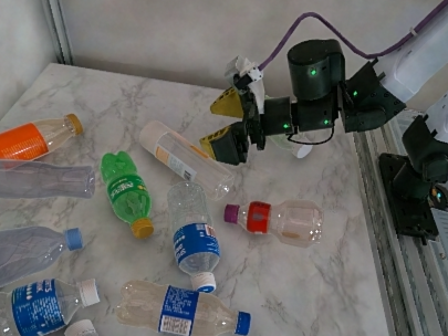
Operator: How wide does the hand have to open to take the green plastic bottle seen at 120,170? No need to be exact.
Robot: 2 inches
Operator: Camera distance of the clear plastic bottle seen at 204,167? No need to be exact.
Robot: 22 inches
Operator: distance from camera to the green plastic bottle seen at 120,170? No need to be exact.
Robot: 21 inches
